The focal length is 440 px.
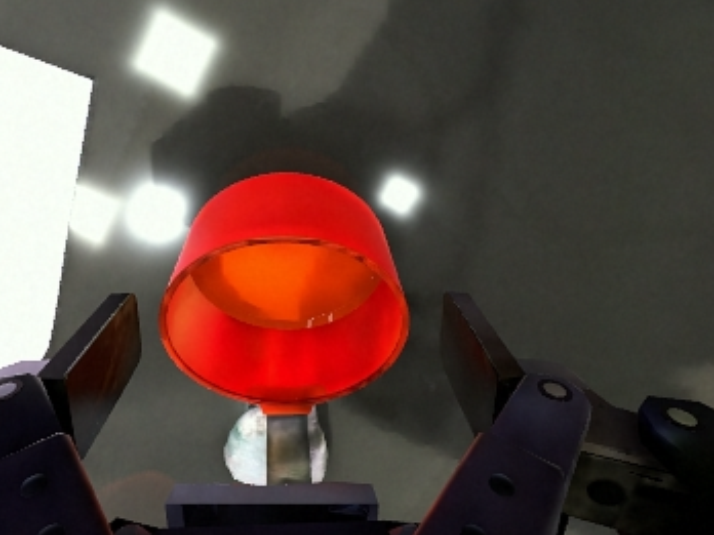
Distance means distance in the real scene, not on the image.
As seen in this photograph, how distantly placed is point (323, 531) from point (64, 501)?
3.3 centimetres

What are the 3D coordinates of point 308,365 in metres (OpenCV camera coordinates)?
(-0.019, 0.032, 0.164)

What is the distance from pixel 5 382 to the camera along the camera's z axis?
8.0cm

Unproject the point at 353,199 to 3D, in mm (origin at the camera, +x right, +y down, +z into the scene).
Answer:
(-2, -23, 134)

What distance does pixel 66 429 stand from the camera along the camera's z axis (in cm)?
9.2

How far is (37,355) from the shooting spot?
16.8 cm

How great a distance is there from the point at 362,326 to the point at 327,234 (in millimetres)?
61

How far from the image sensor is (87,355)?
0.312 feet

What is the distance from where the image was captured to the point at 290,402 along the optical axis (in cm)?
15.2

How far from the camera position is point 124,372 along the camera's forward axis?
11.6cm

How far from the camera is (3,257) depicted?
0.15 m

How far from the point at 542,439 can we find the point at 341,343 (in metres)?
0.09

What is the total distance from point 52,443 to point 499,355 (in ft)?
0.28

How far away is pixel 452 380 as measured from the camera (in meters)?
0.13
